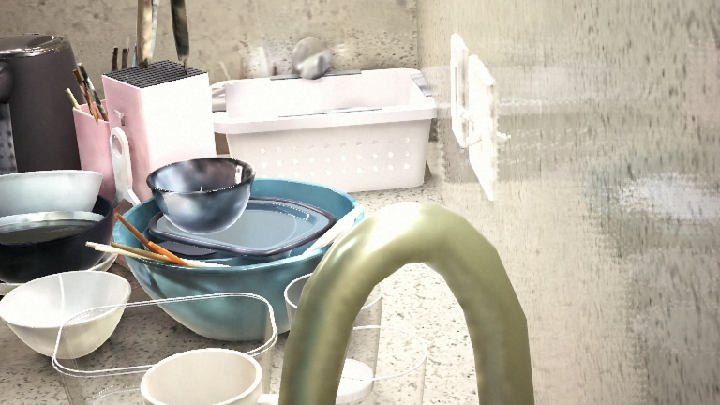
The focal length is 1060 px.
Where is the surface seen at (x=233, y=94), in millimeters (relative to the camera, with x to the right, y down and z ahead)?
(-191, -164, 1598)

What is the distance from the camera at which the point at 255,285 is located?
100.3 centimetres

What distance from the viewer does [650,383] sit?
55.2cm

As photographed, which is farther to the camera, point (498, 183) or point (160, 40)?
point (160, 40)

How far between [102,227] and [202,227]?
0.513ft

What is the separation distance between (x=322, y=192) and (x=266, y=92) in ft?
1.48

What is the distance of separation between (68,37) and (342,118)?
1.559 ft

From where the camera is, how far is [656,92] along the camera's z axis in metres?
0.51

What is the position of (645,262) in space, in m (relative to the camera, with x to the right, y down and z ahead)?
(0.148, 0.031, 0.547)

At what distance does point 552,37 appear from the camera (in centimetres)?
72.3

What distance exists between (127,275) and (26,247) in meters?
0.14

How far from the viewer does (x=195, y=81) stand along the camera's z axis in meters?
1.19

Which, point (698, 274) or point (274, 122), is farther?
point (274, 122)

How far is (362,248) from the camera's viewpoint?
1.369ft

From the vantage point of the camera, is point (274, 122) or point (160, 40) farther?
point (160, 40)

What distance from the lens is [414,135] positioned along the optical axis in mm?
1456

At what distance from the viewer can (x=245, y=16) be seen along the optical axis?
1599mm
